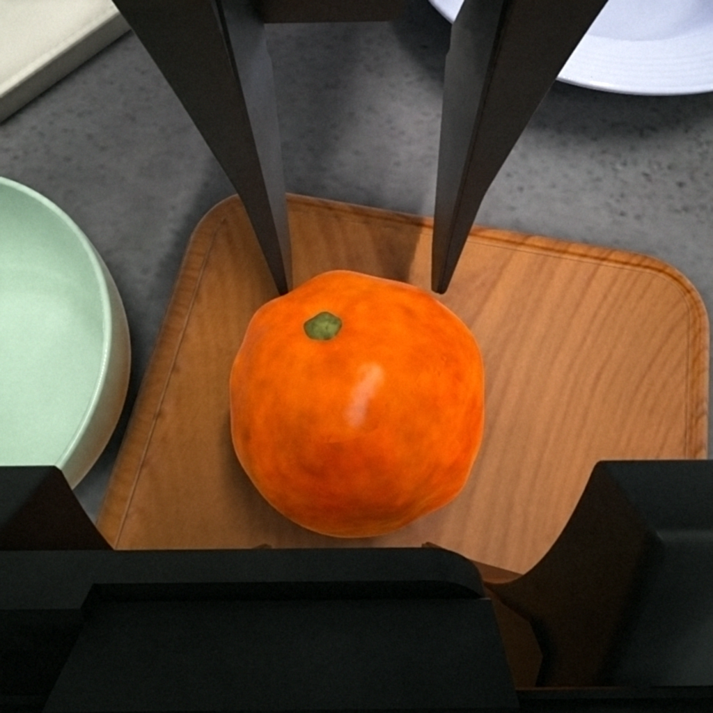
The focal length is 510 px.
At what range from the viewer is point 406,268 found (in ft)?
0.681

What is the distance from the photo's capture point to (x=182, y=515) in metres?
0.182

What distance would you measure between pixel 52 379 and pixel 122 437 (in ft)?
0.127

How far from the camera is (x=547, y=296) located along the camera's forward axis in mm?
203

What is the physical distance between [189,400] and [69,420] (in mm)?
55

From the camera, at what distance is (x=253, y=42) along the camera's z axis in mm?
122

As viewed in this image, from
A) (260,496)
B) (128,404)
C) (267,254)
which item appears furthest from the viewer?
(128,404)

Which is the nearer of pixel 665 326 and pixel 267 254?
pixel 267 254

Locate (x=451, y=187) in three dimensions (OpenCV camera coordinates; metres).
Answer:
(0.025, -0.045, 0.135)

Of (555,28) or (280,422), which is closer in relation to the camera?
(555,28)

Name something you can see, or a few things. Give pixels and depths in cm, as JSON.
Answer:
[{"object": "orange", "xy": [393, 367], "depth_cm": 11.6}]

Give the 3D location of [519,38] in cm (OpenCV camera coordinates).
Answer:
(3.0, -5.9, 9.5)

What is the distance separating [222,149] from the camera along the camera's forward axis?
0.377 feet

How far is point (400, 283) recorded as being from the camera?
142mm

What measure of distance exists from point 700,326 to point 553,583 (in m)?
0.182

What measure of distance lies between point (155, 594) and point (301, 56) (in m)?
0.283

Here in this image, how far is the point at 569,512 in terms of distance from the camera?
0.180 metres

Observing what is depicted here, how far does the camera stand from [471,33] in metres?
0.117
